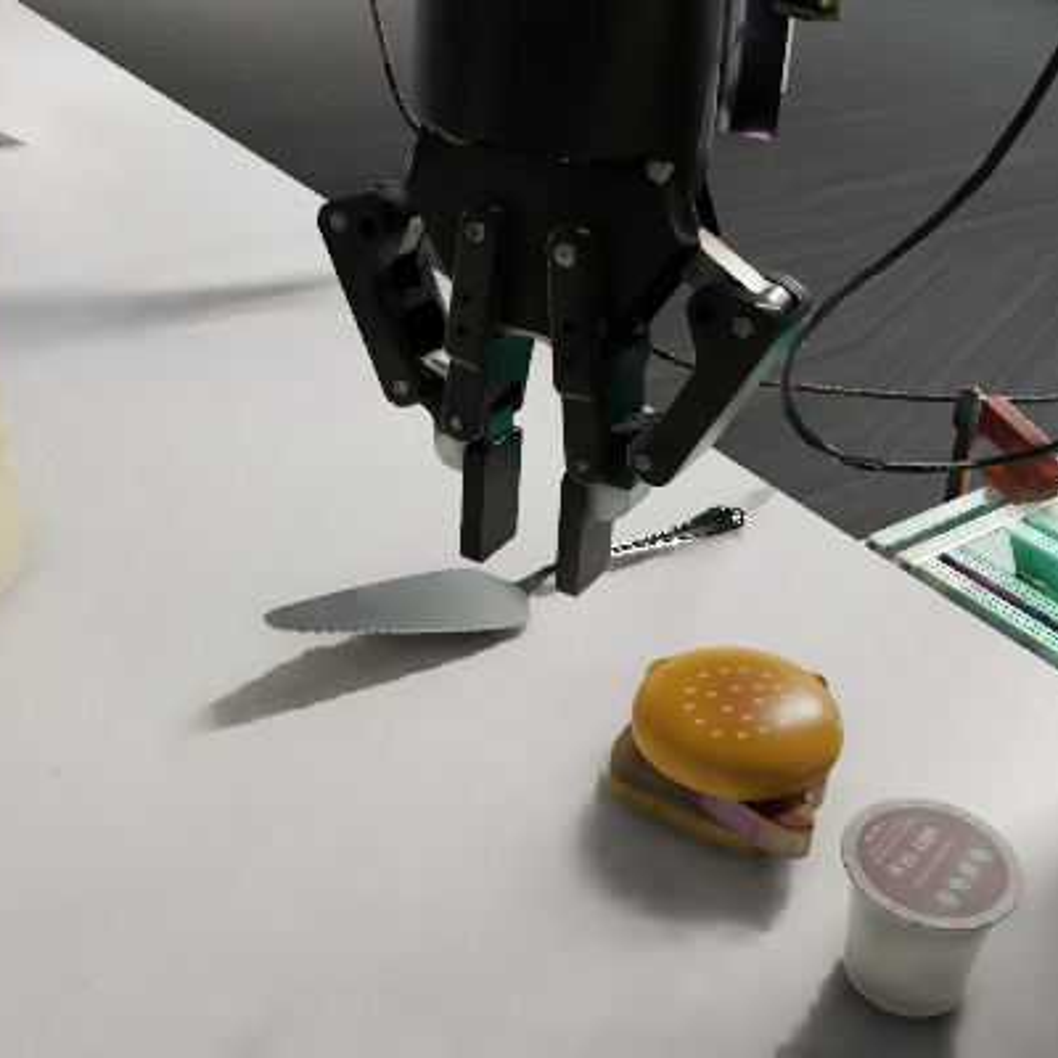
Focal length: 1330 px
(1) Width across the coffee pod, please. (Unit: m)
Solution: 0.045 metres.
(2) how far away is the cake server at (461, 609) from the camera in this shot
(Unit: m)
Solution: 0.525 metres.
(3) What's the minimum gripper opening that fits around the orange toy bun at (760, 752) in m?
Solution: 0.070 metres.
